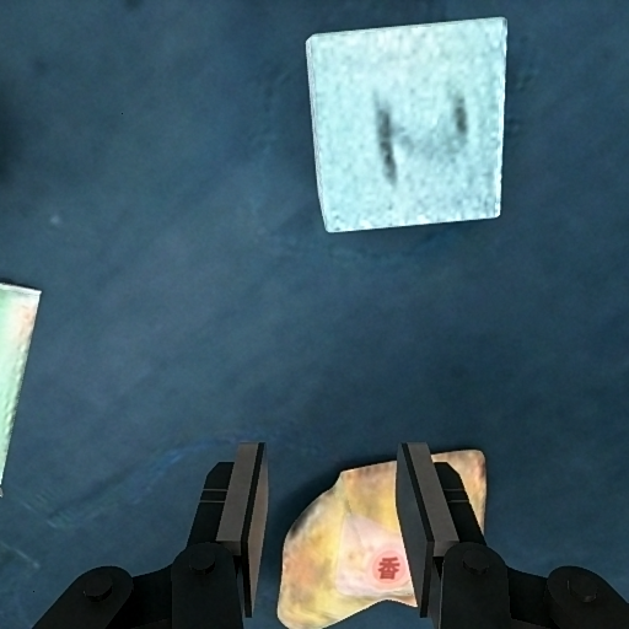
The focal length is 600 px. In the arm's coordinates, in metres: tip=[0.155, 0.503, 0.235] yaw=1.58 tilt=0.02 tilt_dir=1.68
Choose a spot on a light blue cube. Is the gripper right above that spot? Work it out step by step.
Light blue cube: at (387, 101)
Spot straight below the gripper: (315, 267)
Gap right in the image ≈ 0.024 m
Gap up in the image ≈ 0.087 m
Image right, in the arm's axes = (cos(yaw), sin(yaw)) = (cos(1.58), sin(1.58)) = (-0.009, 1.000)
Image up, in the arm's axes = (-sin(yaw), cos(yaw)) = (-1.000, -0.009)
Move = gap right × image right + gap up × image up = 0.024 × (-0.009, 1.000) + 0.087 × (-1.000, -0.009) = (-0.087, 0.023) m
New position = tip + move = (0.155, 0.503) + (-0.087, 0.023) = (0.068, 0.526) m
Length of the move = √((-0.087)² + 0.023²) = 0.090 m
Lined up (within 0.02 m)? 0.090 ≥ 0.02, so no
